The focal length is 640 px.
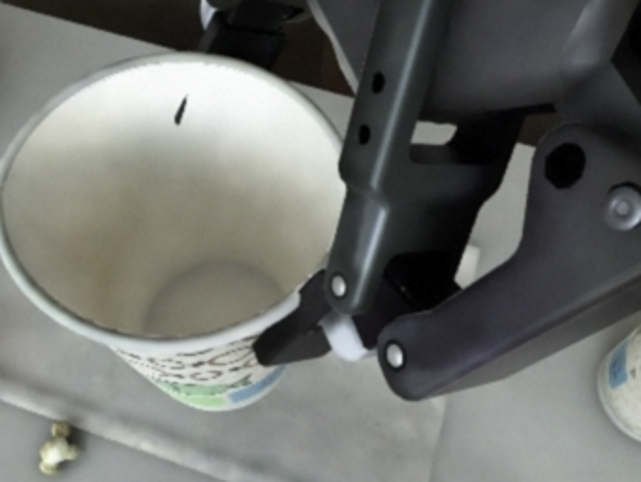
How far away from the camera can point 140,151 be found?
19.1cm

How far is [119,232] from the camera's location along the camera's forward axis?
8.21 inches

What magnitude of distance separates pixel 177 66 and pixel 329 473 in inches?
9.36

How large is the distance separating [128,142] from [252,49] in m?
0.05

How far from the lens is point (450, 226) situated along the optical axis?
0.12 meters

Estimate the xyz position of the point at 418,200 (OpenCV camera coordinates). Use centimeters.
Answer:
(1.8, -0.7, 11.6)

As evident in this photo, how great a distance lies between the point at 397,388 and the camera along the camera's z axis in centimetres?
11.2

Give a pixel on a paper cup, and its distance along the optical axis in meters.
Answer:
(207, 243), 0.247 meters

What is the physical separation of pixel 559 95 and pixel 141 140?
0.423ft

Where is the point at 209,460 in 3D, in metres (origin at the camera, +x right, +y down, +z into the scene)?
(-0.058, 0.114, 0.326)

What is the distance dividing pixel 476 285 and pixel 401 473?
10.50 inches

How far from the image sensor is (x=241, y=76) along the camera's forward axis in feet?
0.55

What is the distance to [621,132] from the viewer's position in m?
0.09

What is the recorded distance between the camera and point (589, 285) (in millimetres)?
83

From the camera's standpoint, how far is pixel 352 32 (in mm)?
122
